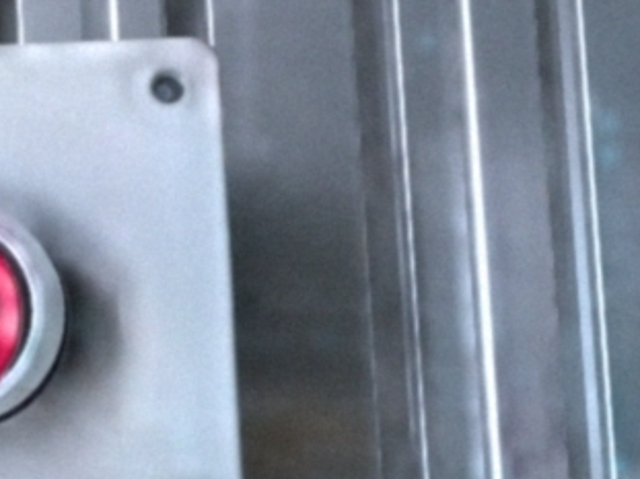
**Camera distance of the spot at pixel (531,165)?**
About 22.8cm.

**Identify whichever of the spot at pixel (19,97) and the spot at pixel (591,323) lies farther from the camera.**
The spot at pixel (591,323).

**What's the distance to the spot at pixel (480,323) from the camera position?**
About 22.3cm.

**camera to the grey button box at pixel (50,231) distance pls**
About 13.1cm.

**Next, the distance between the grey button box at pixel (50,231) and the spot at pixel (591,323).**
About 13.8cm.

**Checking: how far is the spot at pixel (624,118) from my camera right now?**
About 23.2cm.

